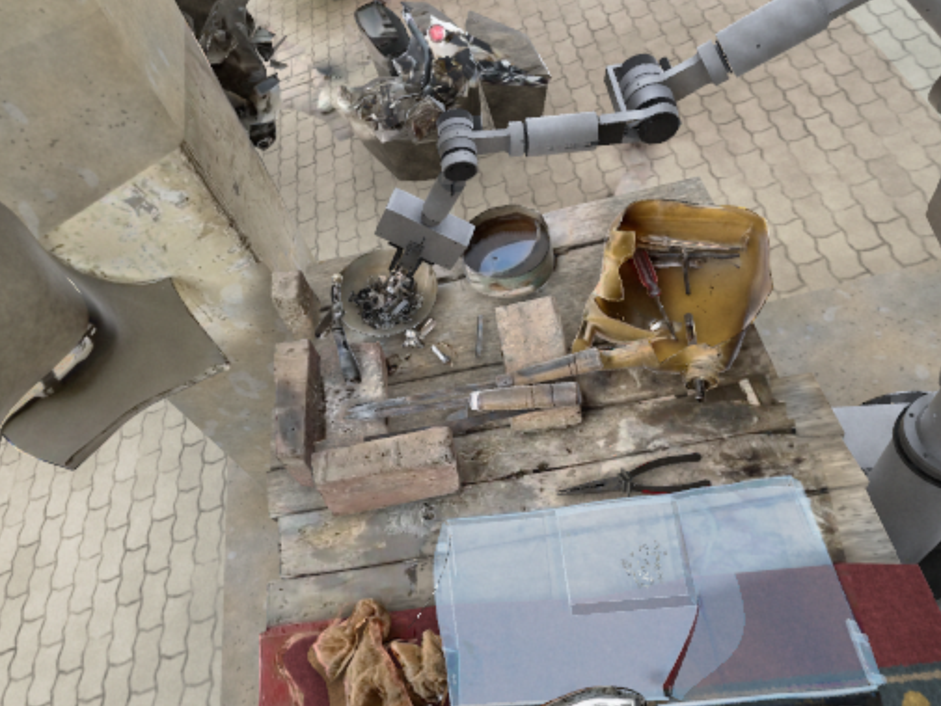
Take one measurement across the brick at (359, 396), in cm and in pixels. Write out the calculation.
Real size ≈ 11.4 cm
Edge pixels: (318, 398), (387, 395)
Size in the image = √((387 - 318)² + (398 - 395)²) = 69 px
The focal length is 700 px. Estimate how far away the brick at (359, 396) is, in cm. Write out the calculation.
Depth = focal length · real size / size in the image = 700 · 11.4 / 69 = 115.7 cm
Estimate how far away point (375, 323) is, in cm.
127.6
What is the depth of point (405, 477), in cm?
100.5
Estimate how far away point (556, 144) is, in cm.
97.6
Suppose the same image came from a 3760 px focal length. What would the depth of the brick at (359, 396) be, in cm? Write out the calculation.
Depth = focal length · real size / size in the image = 3760 · 11.4 / 69 = 621.2 cm
